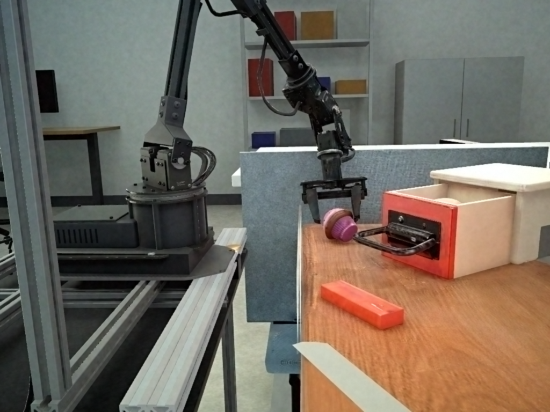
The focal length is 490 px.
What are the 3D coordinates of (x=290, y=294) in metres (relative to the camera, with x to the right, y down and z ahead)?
(0.029, 0.160, 0.883)

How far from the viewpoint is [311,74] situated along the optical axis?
27.86 inches

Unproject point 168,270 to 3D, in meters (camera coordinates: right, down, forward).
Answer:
(-0.127, 0.077, 0.580)

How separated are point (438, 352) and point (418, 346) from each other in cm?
1.7

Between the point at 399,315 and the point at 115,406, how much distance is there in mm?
259

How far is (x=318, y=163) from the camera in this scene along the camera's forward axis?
0.823 meters

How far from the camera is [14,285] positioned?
687 mm

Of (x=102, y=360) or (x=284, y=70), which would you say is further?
(x=284, y=70)

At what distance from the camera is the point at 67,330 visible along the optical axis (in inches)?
21.41

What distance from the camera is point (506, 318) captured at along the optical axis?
45.5 cm

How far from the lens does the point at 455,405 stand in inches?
12.88

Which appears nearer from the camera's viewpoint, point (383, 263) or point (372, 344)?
point (372, 344)

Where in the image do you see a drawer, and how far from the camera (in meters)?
(450, 244), 0.548 meters

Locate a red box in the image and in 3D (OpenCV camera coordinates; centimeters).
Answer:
(370, 310), at (8.7, 9.6, 44.6)

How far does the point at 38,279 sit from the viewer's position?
32.8 cm

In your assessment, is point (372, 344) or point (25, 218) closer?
point (25, 218)

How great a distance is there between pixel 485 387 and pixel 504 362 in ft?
0.145

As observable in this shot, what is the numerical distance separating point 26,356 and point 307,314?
285mm

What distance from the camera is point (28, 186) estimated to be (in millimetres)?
315
